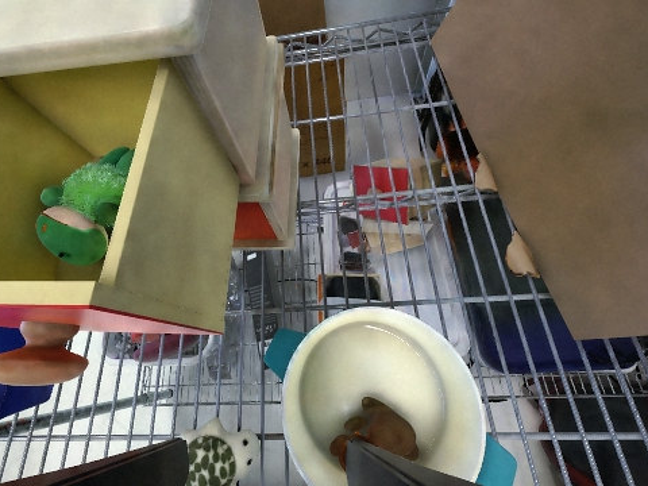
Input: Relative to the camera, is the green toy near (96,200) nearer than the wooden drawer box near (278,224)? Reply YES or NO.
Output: YES.
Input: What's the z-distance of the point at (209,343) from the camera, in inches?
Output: 27 inches.
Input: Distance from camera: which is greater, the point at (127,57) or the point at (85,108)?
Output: The point at (85,108).
